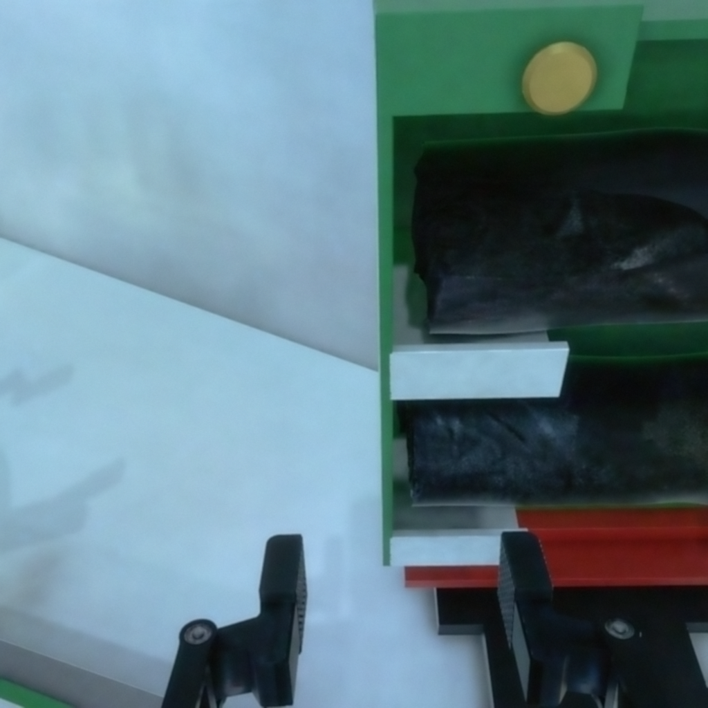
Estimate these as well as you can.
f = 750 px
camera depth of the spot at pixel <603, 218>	6.4 inches.
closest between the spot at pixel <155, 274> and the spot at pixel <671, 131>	The spot at pixel <671, 131>.
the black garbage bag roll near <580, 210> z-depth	6.4 inches.
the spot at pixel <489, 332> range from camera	7.4 inches.
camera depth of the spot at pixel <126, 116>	17.8 inches.
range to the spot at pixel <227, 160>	17.0 inches.
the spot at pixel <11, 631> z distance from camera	13.8 inches.
